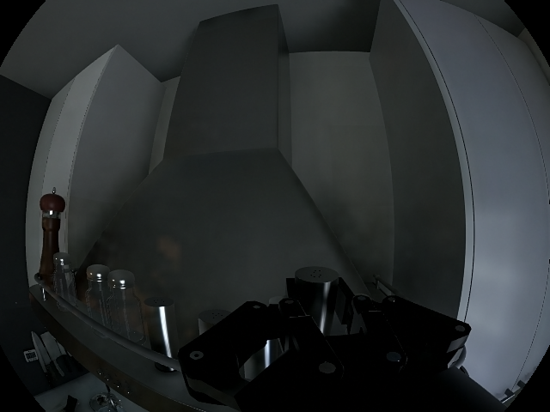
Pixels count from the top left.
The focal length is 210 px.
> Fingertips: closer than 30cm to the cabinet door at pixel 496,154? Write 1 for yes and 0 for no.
0
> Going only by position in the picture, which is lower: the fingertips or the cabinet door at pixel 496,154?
the fingertips
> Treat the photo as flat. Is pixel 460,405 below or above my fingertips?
below
